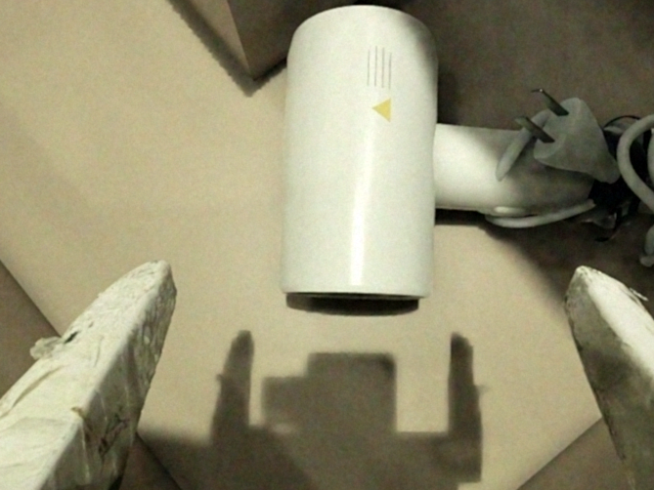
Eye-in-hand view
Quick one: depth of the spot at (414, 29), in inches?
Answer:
8.9
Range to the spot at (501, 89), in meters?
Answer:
0.290
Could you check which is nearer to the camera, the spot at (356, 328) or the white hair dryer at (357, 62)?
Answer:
white hair dryer at (357, 62)
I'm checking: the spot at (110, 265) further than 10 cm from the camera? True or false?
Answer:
True.
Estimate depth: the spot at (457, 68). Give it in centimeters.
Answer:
29.2
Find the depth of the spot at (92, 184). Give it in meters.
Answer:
0.284
